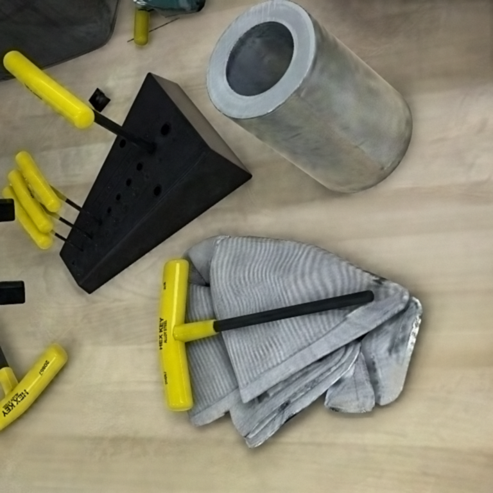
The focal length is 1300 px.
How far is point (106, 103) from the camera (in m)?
1.307
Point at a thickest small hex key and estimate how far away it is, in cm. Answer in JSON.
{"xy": [45, 196], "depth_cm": 112.4}
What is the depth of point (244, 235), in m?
1.144
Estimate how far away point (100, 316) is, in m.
1.212
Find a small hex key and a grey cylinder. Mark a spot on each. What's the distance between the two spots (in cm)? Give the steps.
Small hex key: at (42, 223), depth ≈ 112.6 cm
Grey cylinder: at (357, 126), depth ≈ 101.9 cm
Difference in the image plane ≈ 27.3 cm
Depth difference = 112.6 − 101.9 = 10.7 cm
Distance = √(difference in the image plane² + depth difference²) = √(27.3² + 10.7²) = 29.3 cm
